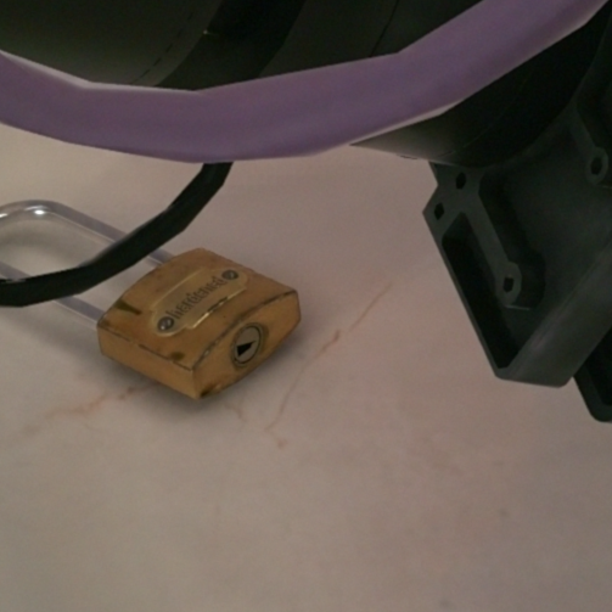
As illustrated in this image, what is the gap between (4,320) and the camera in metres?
0.575

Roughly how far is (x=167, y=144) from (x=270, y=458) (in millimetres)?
272

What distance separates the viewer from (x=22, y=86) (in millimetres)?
271

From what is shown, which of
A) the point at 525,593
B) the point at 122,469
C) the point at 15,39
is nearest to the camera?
the point at 15,39

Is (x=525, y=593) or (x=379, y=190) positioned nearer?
(x=525, y=593)

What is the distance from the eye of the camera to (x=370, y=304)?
56.9 cm

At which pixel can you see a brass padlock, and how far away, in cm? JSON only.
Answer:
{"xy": [162, 335], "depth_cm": 54.7}

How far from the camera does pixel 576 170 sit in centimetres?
39.0

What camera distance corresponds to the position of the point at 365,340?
0.560m

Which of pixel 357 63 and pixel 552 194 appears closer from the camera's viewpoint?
pixel 357 63

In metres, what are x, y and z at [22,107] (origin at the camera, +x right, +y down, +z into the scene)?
(-0.027, -0.019, 0.272)

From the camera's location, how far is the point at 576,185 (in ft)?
1.280

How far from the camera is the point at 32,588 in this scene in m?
0.510

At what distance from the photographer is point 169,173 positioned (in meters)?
0.613

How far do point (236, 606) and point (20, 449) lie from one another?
0.206 feet

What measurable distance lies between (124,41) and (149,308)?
0.199 metres

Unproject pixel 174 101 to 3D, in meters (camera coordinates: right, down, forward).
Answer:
(-0.012, -0.019, 0.265)

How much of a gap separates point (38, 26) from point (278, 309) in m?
0.207
